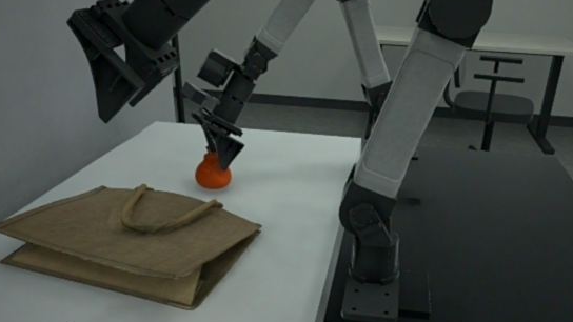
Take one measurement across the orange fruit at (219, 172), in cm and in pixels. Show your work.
True size: about 8.0 cm
Edges: (199, 164), (231, 178)
Apparent size = sqrt((231 - 199)^2 + (178 - 164)^2) = 35 px
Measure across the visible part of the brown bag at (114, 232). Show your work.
True size: about 39.4 cm
Edges: (27, 211), (234, 263)
Apparent size = sqrt((234 - 27)^2 + (263 - 211)^2) = 213 px
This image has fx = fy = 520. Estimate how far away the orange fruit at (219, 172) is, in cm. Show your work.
Distance from the camera = focal length * true size / apparent size = 520 * 8.0 / 35 = 118.9 cm
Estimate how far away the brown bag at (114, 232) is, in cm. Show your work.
Distance from the camera = focal length * true size / apparent size = 520 * 39.4 / 213 = 96.2 cm
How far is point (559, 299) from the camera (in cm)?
75.5
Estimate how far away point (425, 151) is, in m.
1.304
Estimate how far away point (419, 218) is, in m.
0.969
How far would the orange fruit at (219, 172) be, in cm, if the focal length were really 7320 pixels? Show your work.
Distance from the camera = focal length * true size / apparent size = 7320 * 8.0 / 35 = 1673.1 cm
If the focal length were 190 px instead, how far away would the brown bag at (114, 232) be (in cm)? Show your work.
Distance from the camera = focal length * true size / apparent size = 190 * 39.4 / 213 = 35.1 cm
